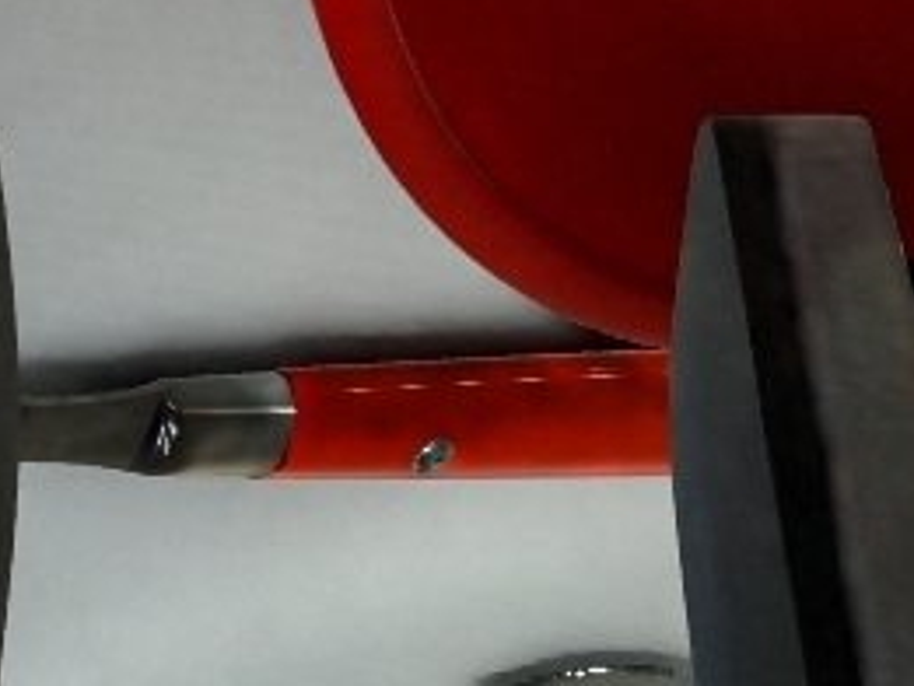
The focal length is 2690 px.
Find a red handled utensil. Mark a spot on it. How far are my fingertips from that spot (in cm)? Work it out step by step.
Where the fingertips would meet: pixel (340, 253), depth ≈ 11.6 cm
Red handled utensil: pixel (355, 428), depth ≈ 28.4 cm
Ahead = object depth - fingertip depth = 28.4 - 11.6 = 16.8 cm
Right of the fingertips ≈ 0.2 cm
Down from the fingertips ≈ 3.5 cm
Straight-line distance = √(ahead² + right² + down²) = √(16.8² + 0.2² + 3.5²) = 17.2 cm
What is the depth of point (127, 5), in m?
0.247
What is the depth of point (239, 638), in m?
0.316
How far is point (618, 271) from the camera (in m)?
0.210
